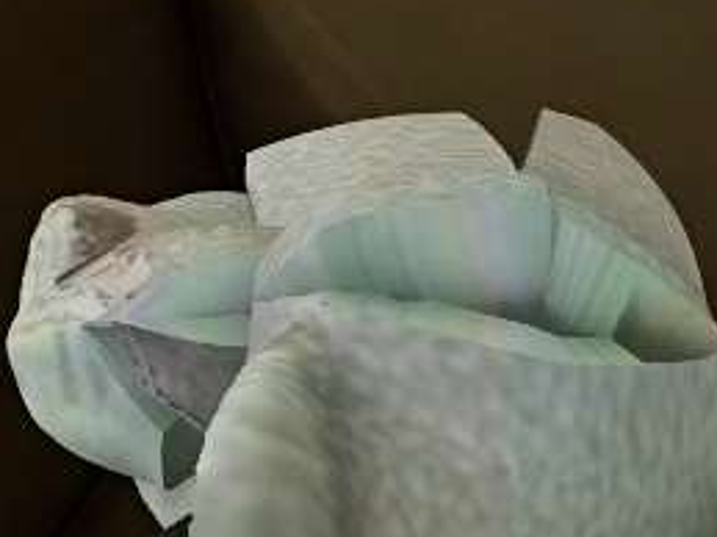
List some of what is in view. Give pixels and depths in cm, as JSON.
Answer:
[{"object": "white cloth", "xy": [507, 372], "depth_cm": 7.9}]

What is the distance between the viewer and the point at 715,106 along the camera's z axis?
354 millimetres

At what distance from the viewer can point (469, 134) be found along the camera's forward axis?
132 mm

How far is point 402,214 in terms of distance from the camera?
0.291 ft

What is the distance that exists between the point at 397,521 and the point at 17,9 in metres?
0.341

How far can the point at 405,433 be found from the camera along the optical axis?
7.7cm

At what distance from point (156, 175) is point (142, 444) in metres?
0.400

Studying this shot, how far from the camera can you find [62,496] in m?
0.458

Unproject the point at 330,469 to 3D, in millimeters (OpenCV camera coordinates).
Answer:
(-3, 20, 75)

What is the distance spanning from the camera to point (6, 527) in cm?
41.7

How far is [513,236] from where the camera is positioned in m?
0.092

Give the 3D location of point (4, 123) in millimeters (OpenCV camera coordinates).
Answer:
(-147, -56, 362)

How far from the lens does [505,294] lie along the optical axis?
0.093 meters
